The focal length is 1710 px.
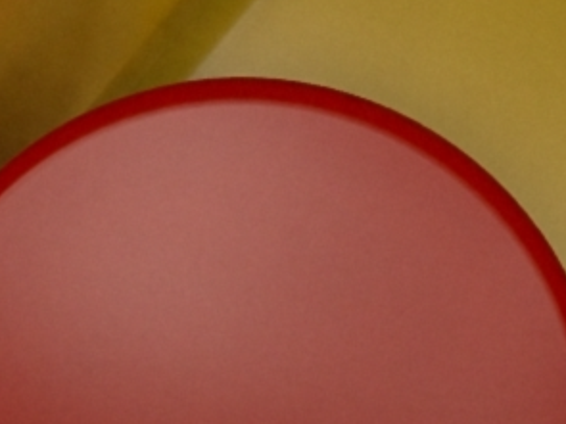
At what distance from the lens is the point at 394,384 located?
0.410 feet

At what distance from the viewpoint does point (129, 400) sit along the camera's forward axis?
0.408 ft

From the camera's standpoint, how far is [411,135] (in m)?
0.126

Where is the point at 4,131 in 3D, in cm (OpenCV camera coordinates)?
(-2.3, -0.7, 14.0)

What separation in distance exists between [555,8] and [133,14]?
0.042 meters

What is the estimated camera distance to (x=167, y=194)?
0.125 metres

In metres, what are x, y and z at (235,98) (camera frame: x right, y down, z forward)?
(-0.004, -0.008, 0.126)

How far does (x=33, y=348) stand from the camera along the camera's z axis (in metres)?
0.125

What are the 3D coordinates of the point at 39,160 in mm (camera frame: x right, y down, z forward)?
(-18, -4, 125)

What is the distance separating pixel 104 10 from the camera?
140mm

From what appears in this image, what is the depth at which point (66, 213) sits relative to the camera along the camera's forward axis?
0.125m

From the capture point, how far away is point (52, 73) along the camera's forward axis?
0.460 ft

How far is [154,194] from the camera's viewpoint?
12.5cm

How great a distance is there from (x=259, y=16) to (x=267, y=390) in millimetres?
50
